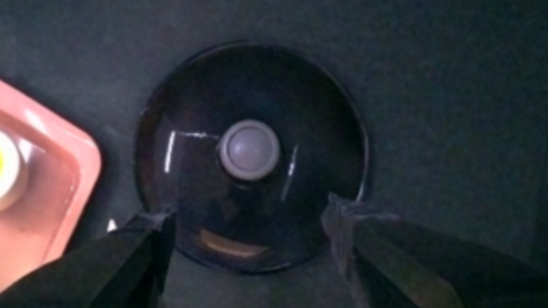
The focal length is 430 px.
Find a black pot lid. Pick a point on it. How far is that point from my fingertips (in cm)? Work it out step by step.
Where the fingertips would meet: pixel (249, 209), depth ≈ 15.1 cm
Black pot lid: pixel (262, 103), depth ≈ 20.4 cm
Ahead = object depth − fingertip depth = 20.4 − 15.1 = 5.3 cm
Right of the fingertips ≈ 0.9 cm
Down from the fingertips ≈ -5.0 cm
Total distance = √(ahead² + right² + down²) = √(5.3² + 0.9² + (-5.0)²) = 7.3 cm
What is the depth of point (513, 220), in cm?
21.2
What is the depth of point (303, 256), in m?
0.209
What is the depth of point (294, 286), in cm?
21.5
